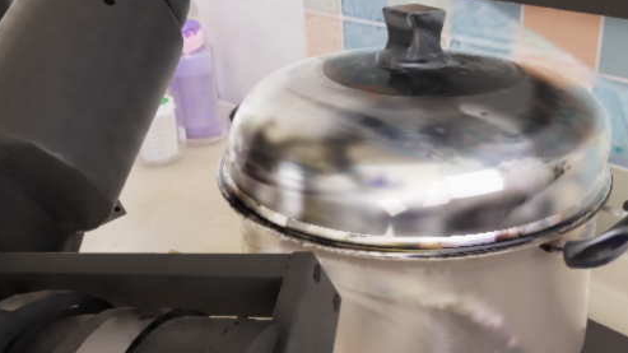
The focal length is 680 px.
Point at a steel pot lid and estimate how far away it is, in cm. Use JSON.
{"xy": [524, 167], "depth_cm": 41.0}
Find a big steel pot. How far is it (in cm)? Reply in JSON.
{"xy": [422, 312], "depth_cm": 43.8}
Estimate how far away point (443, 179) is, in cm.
39.8
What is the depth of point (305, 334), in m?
0.178
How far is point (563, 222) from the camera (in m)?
0.440
